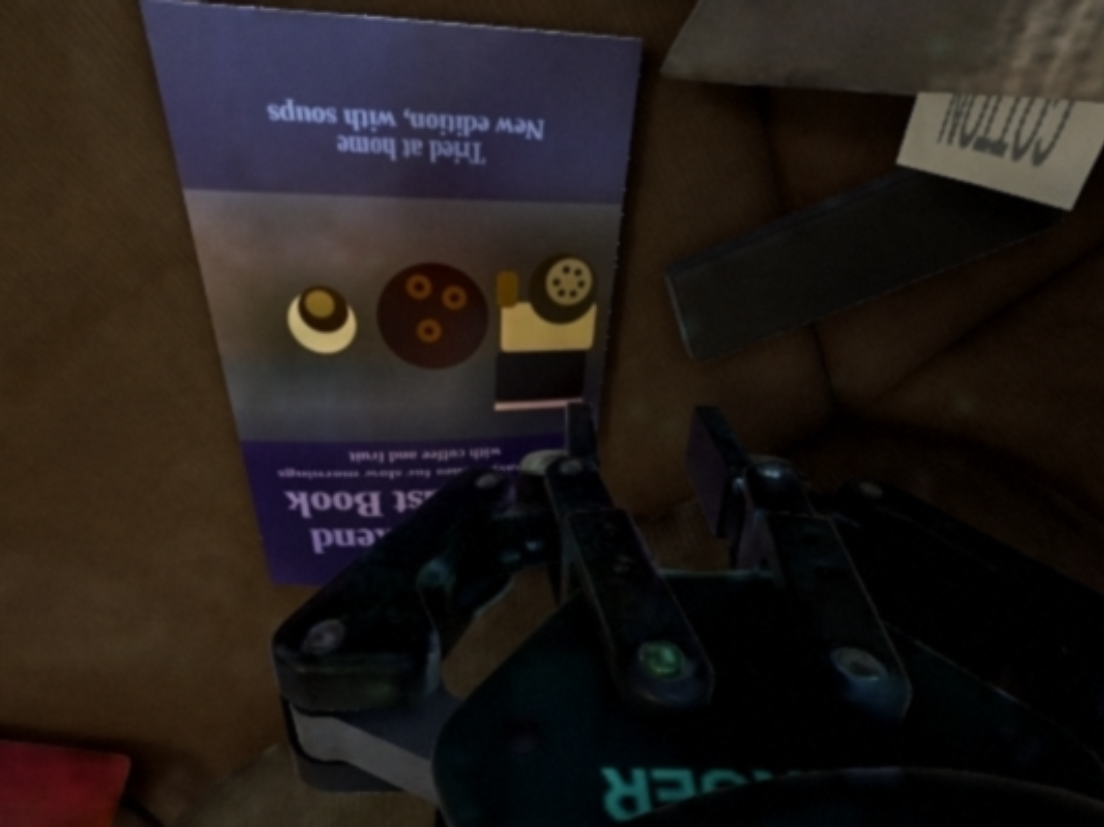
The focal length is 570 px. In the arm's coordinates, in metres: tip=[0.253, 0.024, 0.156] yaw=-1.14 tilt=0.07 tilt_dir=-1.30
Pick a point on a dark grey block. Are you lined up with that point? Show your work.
Dark grey block: at (761, 287)
Where the gripper would land: (600, 352)
Offset right in the image ~ 0.061 m
Offset up in the image ~ 0.029 m
Image right, in the arm's axes = (cos(yaw), sin(yaw)) = (cos(-1.14), sin(-1.14)) = (0.418, -0.909)
Image up, in the arm's axes = (-sin(yaw), cos(yaw)) = (0.909, 0.418)
Move = offset right * image right + offset up * image up = 0.061 * (0.418, -0.909) + 0.029 * (0.909, 0.418) = (0.052, -0.043) m
New position = tip + move = (0.253, 0.024) + (0.052, -0.043) = (0.305, -0.019) m
Length of the move = sqrt(0.052**2 + (-0.043)**2) = 0.067 m
Lined up (within 0.02 m)? 0.067 >= 0.02, so no
